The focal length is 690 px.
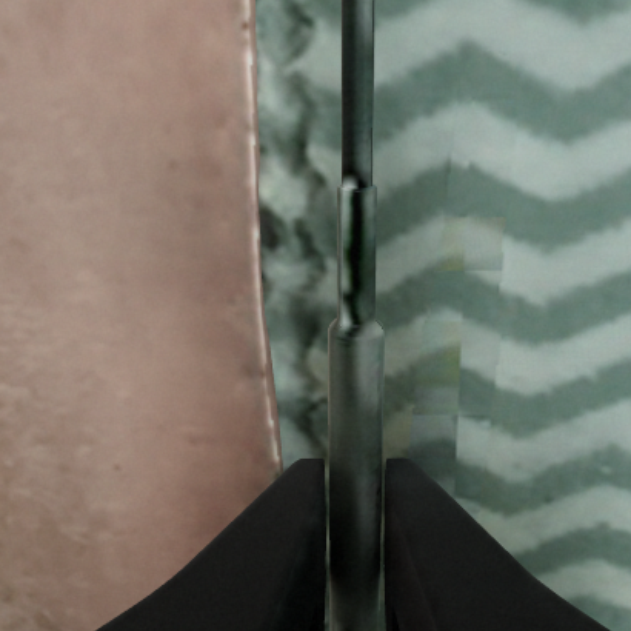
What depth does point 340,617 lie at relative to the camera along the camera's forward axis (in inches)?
3.14

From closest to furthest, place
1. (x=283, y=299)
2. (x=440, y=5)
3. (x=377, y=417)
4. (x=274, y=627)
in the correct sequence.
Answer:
1. (x=274, y=627)
2. (x=377, y=417)
3. (x=440, y=5)
4. (x=283, y=299)

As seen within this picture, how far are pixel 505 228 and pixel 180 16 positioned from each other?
0.059 m

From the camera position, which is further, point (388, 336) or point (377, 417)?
point (388, 336)

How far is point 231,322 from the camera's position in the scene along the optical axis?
119 mm

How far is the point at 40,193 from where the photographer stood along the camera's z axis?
0.369ft

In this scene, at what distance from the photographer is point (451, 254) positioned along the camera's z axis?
0.368 ft

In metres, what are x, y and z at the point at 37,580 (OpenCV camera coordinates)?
(-0.055, 0.053, 0.145)

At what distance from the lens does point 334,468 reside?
73 mm

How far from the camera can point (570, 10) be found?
0.096 metres

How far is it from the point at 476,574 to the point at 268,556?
0.014 m

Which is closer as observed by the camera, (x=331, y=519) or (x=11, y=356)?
(x=331, y=519)

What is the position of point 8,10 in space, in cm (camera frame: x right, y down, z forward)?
(-4.5, -4.5, 10.2)

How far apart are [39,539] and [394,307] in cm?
8.4

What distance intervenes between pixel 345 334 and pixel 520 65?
58 millimetres

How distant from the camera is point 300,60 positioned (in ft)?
0.334

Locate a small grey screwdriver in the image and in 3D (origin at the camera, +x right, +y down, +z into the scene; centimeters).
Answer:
(351, 524), at (0.4, 2.2, 7.4)

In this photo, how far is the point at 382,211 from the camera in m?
0.110
